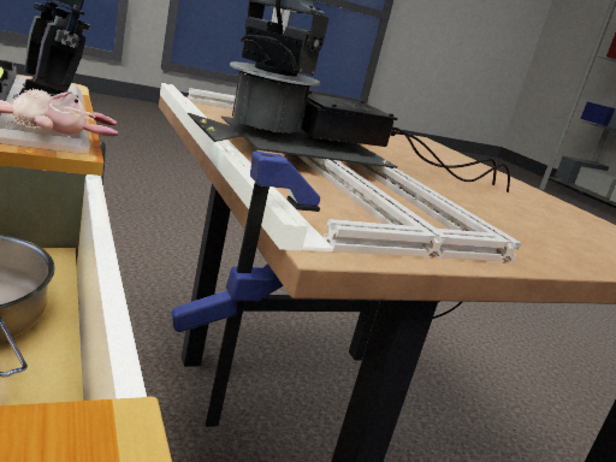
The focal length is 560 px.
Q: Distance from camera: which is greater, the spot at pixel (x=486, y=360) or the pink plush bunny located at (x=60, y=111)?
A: spot at pixel (x=486, y=360)
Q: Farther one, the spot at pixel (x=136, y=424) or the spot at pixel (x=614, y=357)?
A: spot at pixel (x=614, y=357)
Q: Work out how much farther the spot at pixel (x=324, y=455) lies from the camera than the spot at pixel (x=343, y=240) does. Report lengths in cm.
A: 54.2
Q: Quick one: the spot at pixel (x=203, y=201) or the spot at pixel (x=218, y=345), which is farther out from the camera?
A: spot at pixel (x=203, y=201)
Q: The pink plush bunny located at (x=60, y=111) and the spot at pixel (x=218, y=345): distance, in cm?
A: 82.9
